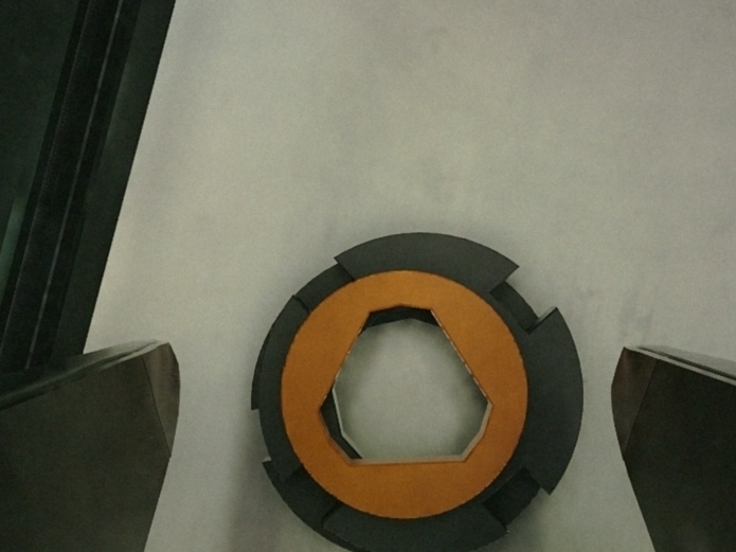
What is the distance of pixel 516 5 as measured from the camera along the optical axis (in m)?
0.172

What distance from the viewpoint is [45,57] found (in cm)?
17.5

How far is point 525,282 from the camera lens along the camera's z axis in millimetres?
171

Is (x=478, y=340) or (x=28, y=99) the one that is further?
(x=28, y=99)

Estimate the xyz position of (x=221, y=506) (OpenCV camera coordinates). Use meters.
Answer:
(-0.032, 0.050, 0.171)

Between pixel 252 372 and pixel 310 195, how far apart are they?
0.041 m

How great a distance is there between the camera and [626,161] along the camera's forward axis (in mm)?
171

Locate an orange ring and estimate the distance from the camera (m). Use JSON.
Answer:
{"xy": [382, 480], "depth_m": 0.152}

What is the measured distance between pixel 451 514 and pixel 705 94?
0.348ft

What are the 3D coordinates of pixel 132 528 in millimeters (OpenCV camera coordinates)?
(-32, 35, 108)

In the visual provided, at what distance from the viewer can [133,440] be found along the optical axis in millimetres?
107

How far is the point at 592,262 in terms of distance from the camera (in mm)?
171

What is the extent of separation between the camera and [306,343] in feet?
0.502

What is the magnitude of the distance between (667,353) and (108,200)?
0.429ft

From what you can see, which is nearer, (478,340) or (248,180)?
(478,340)

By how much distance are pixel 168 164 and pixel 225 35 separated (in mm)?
31

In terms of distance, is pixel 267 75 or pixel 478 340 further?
pixel 267 75

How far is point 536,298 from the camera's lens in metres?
0.171
